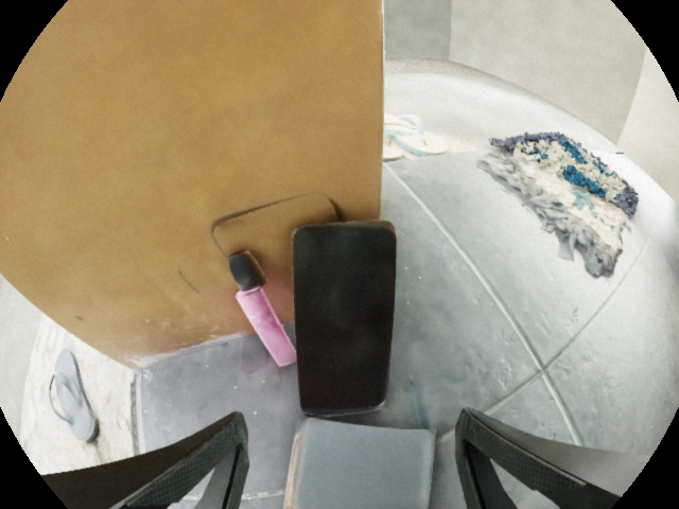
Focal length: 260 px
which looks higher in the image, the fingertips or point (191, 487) The fingertips.
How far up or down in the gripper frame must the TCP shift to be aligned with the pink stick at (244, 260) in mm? 47 mm up.
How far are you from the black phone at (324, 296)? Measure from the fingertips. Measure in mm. 96 mm.
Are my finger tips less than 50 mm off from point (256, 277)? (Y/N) N.
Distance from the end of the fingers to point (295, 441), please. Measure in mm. 117 mm.
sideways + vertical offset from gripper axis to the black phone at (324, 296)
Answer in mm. 14 mm left, 23 mm up.
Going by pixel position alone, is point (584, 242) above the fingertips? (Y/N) Y.
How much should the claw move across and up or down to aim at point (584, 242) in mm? 384 mm right, 51 mm up.
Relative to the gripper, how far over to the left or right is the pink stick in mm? 65 mm left.
